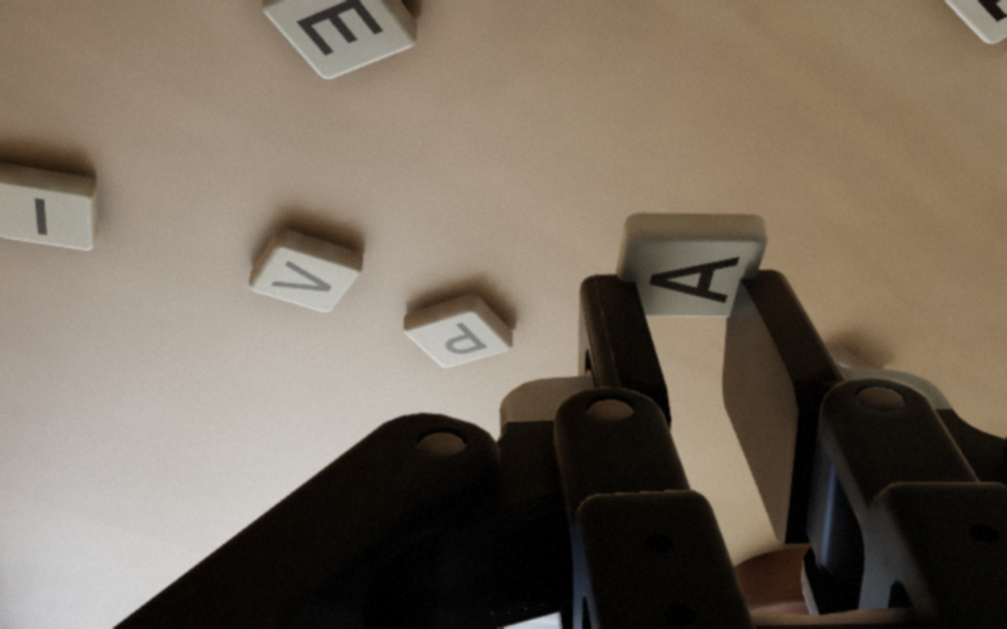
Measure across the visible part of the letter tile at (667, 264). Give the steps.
Actual size: about 1.9 cm
Opposite edges: (617, 264), (758, 266)
Apparent size = sqrt((758 - 617)^2 + (266 - 264)^2) = 141 px
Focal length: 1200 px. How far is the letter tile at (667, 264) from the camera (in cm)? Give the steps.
Depth = focal length * actual size / apparent size = 1200 * 1.9 / 141 = 16.2 cm
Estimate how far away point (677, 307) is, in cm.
17.0
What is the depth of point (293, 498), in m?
0.114
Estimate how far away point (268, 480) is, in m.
0.335
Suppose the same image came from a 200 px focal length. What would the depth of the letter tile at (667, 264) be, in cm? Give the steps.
Depth = focal length * actual size / apparent size = 200 * 1.9 / 141 = 2.7 cm
